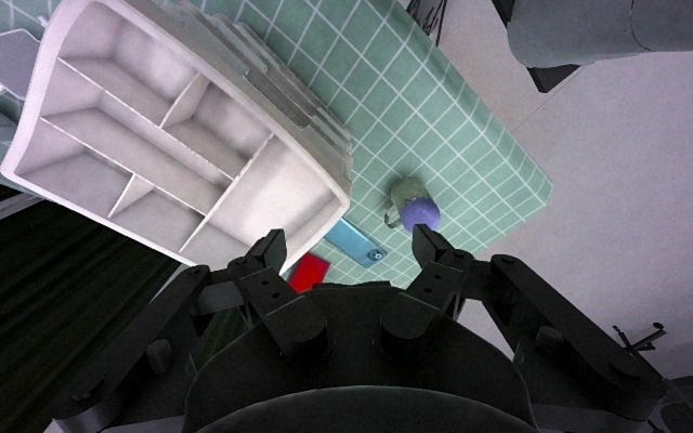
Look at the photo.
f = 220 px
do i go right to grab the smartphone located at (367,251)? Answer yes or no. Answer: Yes
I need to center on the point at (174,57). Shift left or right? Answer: Left
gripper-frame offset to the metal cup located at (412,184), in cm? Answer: Right: 12.0 centimeters, down: 1.8 centimeters and forward: 25.5 centimeters
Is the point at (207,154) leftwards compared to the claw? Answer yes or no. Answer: Yes
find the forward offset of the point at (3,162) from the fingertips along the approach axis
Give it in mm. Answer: 23 millimeters
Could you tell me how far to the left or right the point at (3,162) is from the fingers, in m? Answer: Left: 0.245 meters
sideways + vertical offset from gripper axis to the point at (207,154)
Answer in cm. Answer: Left: 11.2 centimeters and up: 5.1 centimeters
